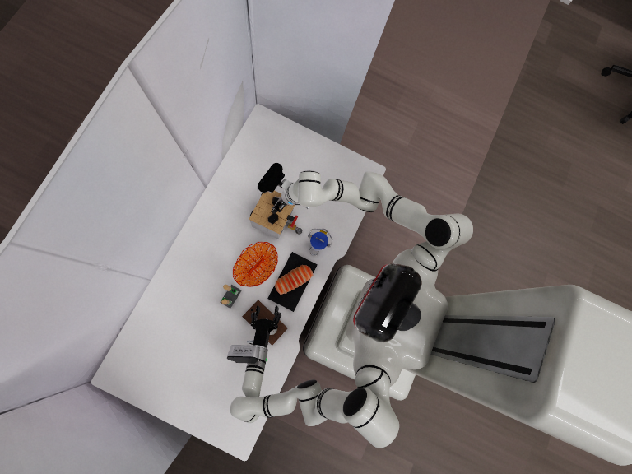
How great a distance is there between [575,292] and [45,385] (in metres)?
1.272

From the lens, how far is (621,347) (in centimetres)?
53.7

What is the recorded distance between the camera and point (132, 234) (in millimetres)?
1064

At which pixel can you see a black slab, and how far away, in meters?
[290,298], 1.381 meters

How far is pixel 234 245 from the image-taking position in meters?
1.407

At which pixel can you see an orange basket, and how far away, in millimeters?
(265,274), 1371 millimeters

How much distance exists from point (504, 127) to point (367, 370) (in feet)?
7.238

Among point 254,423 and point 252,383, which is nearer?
point 252,383

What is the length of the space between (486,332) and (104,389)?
4.014 feet

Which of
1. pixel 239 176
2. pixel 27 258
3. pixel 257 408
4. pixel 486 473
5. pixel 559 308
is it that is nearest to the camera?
pixel 559 308

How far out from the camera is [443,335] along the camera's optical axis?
90.4cm

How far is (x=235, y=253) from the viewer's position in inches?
55.20

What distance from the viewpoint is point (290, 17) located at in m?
1.078

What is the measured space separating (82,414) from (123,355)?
0.216 metres

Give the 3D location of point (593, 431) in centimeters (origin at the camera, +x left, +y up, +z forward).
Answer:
(-37.8, -26.5, 51.1)

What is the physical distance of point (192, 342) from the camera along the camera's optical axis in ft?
4.349

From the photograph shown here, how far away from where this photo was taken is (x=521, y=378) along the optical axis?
22.71 inches

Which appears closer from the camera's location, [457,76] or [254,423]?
[254,423]

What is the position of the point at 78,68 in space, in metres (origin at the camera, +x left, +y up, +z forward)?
(1.433, 1.016, 2.268)
